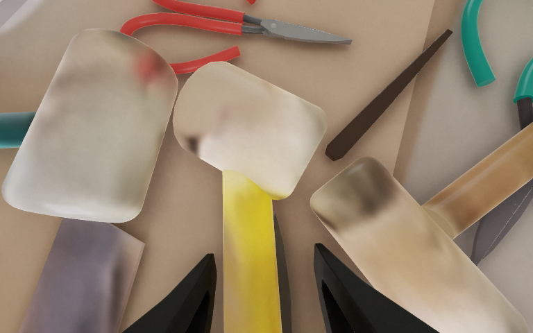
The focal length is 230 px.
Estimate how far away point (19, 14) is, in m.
0.170
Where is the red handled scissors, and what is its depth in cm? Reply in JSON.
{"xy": [214, 25], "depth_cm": 15.4}
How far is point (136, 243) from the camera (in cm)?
12.1
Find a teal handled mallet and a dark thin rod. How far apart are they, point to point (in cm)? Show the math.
Teal handled mallet: pixel (114, 158), depth: about 9.4 cm
Dark thin rod: pixel (357, 125), depth: about 13.5 cm
Difference in the image plane: about 11.6 cm
Depth difference = 13.5 - 9.4 = 4.1 cm
Distance = sqrt(difference in the image plane^2 + depth difference^2) = sqrt(11.6^2 + 4.1^2) = 12.3 cm
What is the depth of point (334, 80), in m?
0.149
